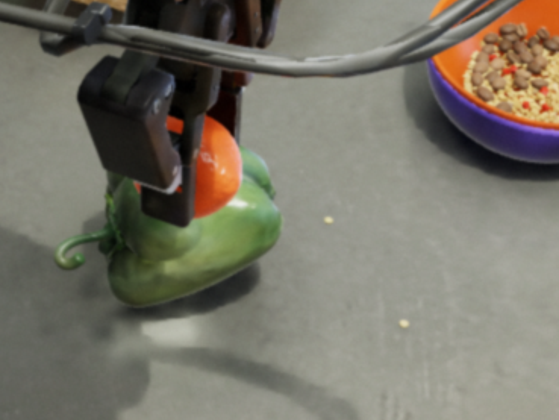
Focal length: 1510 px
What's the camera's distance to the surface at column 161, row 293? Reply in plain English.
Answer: The surface at column 161, row 293 sits 742 millimetres from the camera.
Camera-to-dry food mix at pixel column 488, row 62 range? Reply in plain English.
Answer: The dry food mix at pixel column 488, row 62 is at a depth of 900 millimetres.
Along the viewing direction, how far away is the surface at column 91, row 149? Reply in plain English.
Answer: The camera is separated from the surface at column 91, row 149 by 845 millimetres.
